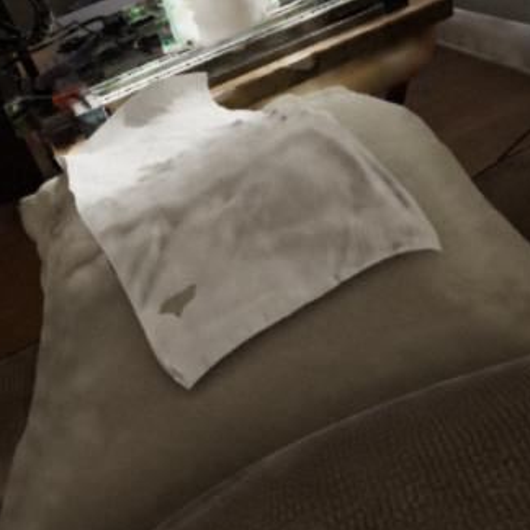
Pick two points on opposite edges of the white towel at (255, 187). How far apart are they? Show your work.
True span ≈ 19.2 cm
Edges: (113, 266), (353, 134)
Span in the image = sqrt((353 - 113)^2 + (266 - 134)^2) = 274 px
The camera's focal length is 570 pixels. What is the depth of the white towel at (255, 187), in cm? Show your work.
Depth = focal length * true span / span in the image = 570 * 19.2 / 274 = 39.9 cm
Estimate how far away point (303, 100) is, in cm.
56.5
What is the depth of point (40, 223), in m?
0.612
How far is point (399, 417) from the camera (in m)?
0.236
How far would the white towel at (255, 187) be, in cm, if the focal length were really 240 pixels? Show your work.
Depth = focal length * true span / span in the image = 240 * 19.2 / 274 = 16.8 cm
